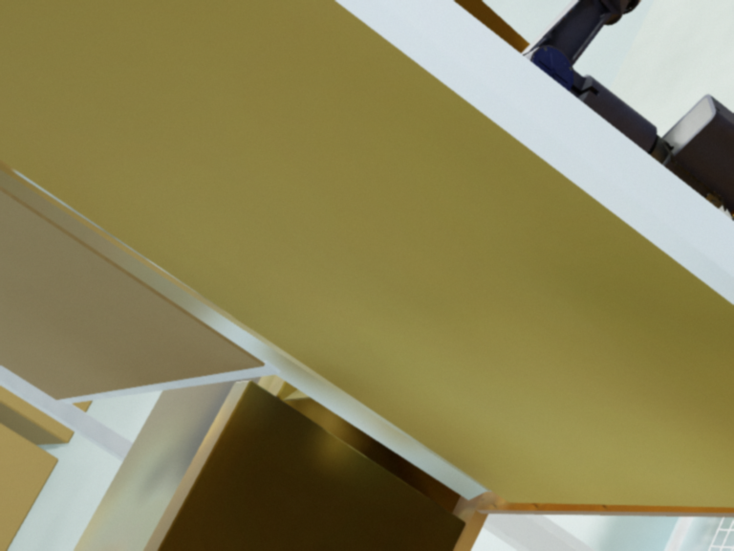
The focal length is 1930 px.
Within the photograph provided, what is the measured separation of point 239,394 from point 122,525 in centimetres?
34.1

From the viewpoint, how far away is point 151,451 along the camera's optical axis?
8.253ft

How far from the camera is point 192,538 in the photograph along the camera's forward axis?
215.1 centimetres

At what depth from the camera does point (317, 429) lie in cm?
223.5

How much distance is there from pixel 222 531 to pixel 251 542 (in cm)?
3.9

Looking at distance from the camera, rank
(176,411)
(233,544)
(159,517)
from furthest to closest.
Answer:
(176,411)
(159,517)
(233,544)

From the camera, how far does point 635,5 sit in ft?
6.08

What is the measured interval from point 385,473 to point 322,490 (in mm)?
85

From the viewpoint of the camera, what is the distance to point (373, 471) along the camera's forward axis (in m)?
2.26

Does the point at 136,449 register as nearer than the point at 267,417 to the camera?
No

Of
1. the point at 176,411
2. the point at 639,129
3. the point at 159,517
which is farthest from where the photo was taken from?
the point at 176,411

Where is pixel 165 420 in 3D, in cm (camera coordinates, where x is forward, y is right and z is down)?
(254.1, -26.5, 19.1)

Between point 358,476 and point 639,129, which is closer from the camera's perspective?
point 639,129

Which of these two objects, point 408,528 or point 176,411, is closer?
point 408,528

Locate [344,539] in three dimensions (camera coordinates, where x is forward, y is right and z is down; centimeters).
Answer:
(223.7, -2.6, 30.7)

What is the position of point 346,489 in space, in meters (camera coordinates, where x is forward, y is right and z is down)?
(2.245, -0.024, 0.249)

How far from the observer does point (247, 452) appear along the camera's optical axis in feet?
7.19

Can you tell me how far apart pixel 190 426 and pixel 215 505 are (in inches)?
11.63

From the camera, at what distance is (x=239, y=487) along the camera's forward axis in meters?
2.18

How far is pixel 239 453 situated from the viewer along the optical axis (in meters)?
2.19

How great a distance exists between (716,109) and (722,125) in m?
0.02

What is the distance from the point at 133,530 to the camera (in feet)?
7.88

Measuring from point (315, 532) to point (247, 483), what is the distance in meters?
0.10
